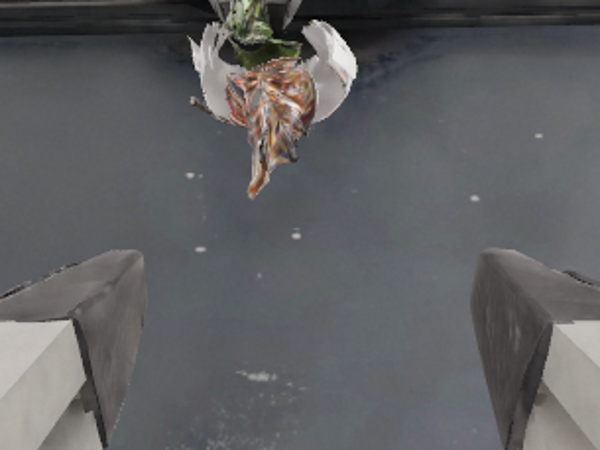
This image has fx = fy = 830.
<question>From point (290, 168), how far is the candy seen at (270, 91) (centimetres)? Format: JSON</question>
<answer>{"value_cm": 25.1}</answer>
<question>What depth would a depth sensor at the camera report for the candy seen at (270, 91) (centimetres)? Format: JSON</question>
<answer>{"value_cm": 15.5}</answer>
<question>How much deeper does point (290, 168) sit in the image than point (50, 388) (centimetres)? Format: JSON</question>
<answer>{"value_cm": 32.2}</answer>
